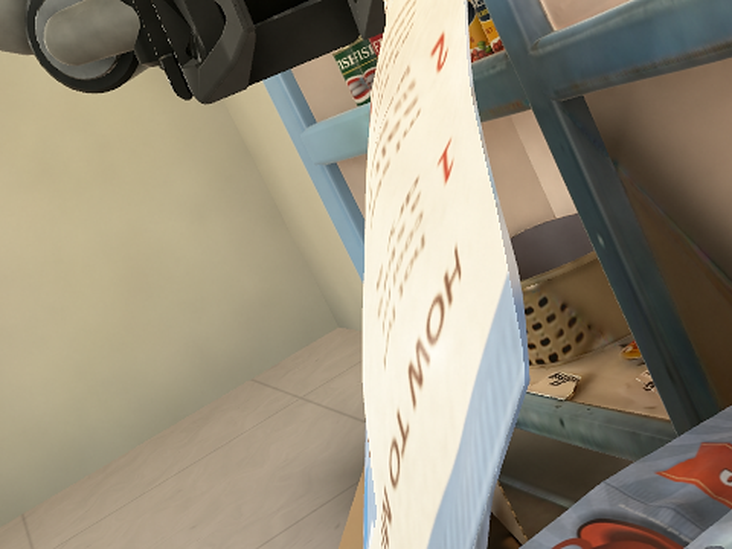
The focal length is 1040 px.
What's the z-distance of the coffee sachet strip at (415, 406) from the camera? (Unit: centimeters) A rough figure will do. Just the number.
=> 8
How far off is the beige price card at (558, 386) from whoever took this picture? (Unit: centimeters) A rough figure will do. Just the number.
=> 112
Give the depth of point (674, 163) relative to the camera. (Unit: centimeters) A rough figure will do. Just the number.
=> 83
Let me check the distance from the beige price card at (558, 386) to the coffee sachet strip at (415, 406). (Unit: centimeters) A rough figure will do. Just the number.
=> 107
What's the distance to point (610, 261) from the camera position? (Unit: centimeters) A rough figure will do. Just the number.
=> 83
